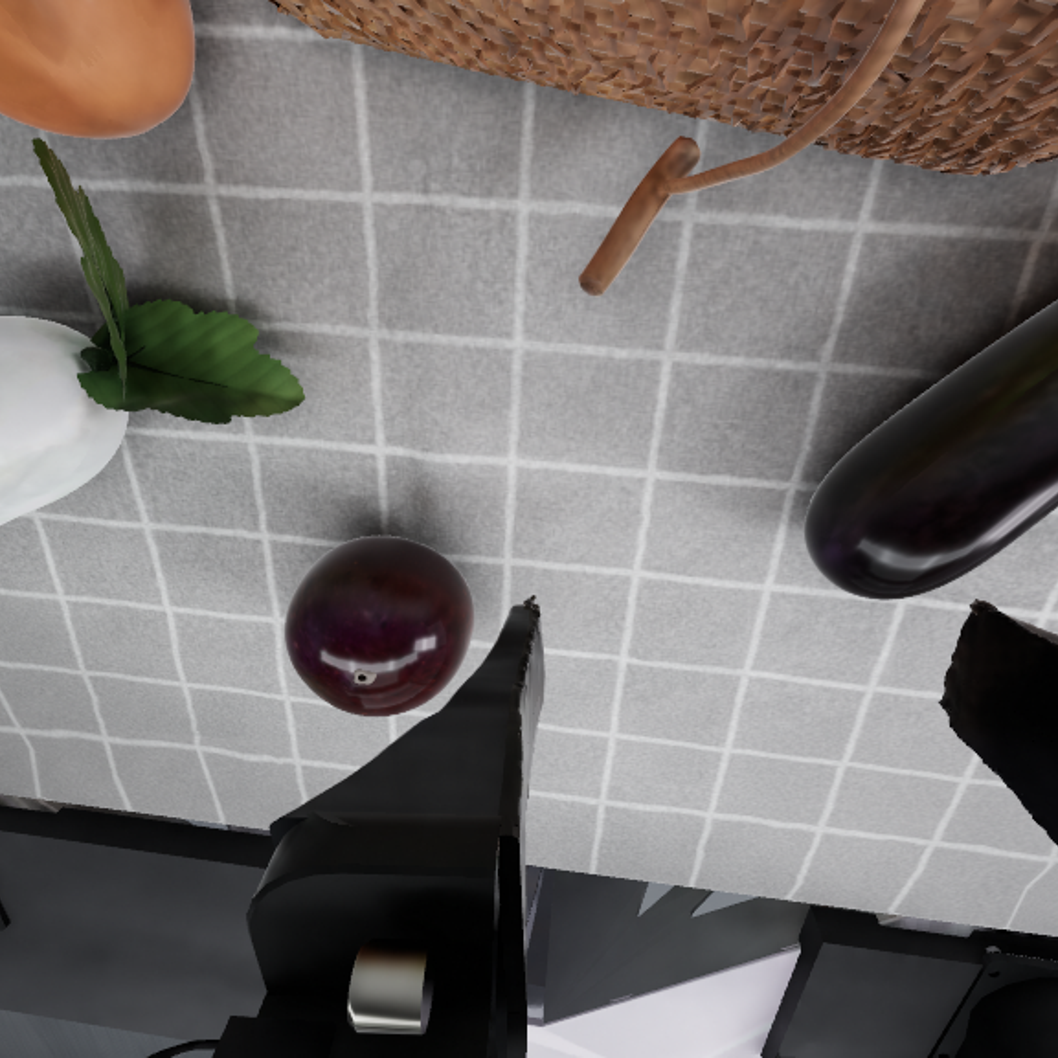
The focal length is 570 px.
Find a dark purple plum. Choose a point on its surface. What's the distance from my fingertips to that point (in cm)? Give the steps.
Where the fingertips would meet: at (749, 645), depth ≈ 12.1 cm
Dark purple plum: at (397, 601), depth ≈ 17.2 cm
Ahead = object depth − fingertip depth = 17.2 − 12.1 = 5.1 cm
Right of the fingertips ≈ -8.7 cm
Down from the fingertips ≈ -0.3 cm
Straight-line distance = √(ahead² + right² + down²) = √(5.1² + (-8.7)² + (-0.3)²) = 10.1 cm
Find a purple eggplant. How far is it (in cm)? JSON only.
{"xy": [1042, 439], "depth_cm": 13.8}
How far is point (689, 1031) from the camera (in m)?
0.33
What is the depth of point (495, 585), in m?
0.22
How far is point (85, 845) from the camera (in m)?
0.30
